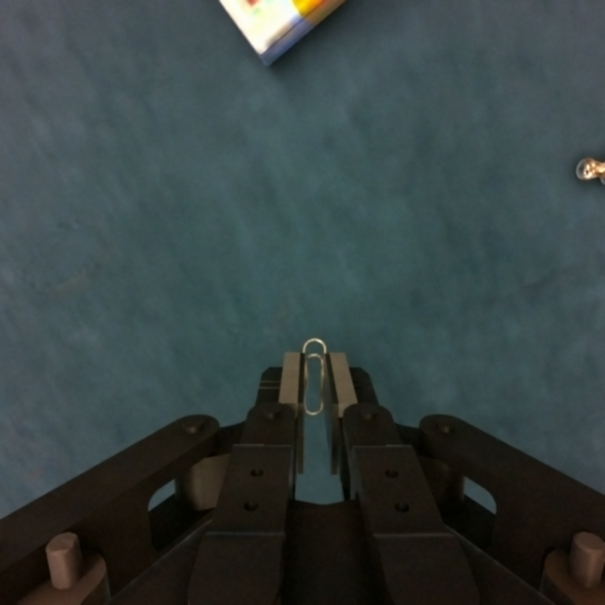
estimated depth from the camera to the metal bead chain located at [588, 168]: 19.1 centimeters
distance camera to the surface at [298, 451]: 13.4 centimeters
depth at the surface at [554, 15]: 18.6 centimeters
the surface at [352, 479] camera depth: 10.3 centimeters
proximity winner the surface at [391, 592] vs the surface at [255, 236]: the surface at [391, 592]
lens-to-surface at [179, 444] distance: 11.0 centimeters
